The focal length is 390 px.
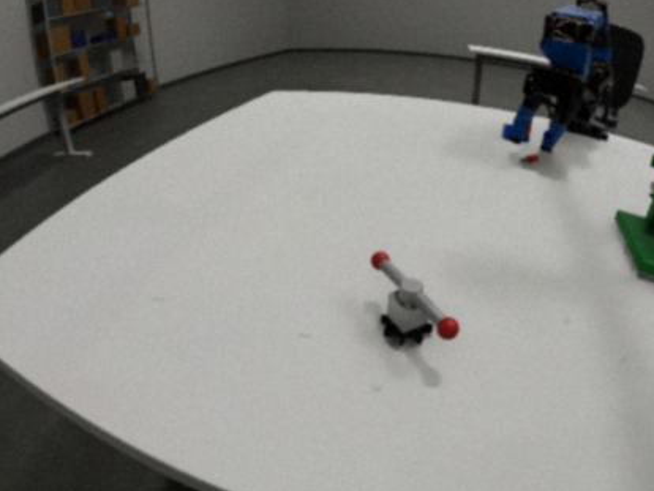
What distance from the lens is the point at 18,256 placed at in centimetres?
29.5

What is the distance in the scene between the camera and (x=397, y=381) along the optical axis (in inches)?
7.14

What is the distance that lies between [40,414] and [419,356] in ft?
4.206

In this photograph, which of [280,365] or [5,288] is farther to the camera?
[5,288]

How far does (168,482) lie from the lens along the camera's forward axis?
0.774 meters

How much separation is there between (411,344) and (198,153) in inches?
15.48

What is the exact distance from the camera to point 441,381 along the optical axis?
0.179 meters

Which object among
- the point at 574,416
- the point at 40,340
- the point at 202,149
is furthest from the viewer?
the point at 202,149

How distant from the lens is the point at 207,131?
0.568m

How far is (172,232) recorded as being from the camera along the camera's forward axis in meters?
0.311

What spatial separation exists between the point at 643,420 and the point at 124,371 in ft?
0.944

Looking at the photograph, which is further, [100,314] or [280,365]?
[100,314]

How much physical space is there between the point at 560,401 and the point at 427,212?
200 mm

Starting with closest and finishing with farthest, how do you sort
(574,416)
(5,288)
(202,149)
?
(574,416), (5,288), (202,149)

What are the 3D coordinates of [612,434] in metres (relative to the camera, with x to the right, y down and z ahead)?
(0.142, 0.093, 0.138)

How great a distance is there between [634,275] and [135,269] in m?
0.396

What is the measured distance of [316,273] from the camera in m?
0.257

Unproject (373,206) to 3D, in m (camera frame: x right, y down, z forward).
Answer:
(0.041, -0.035, 0.337)

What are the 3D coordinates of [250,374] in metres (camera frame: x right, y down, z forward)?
(-0.040, 0.066, 0.188)

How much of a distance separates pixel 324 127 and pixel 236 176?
200 mm

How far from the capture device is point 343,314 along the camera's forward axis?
0.223 metres

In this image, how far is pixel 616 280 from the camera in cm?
23.8

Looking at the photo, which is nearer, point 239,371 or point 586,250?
point 239,371
